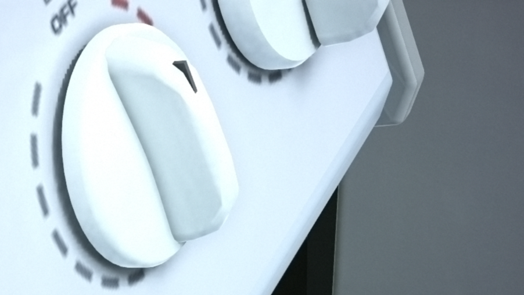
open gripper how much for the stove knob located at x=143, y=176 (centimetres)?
3 cm.
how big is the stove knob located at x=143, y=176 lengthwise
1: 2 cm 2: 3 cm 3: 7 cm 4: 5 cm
4
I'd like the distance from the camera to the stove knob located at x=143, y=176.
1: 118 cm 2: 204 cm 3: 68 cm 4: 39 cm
4
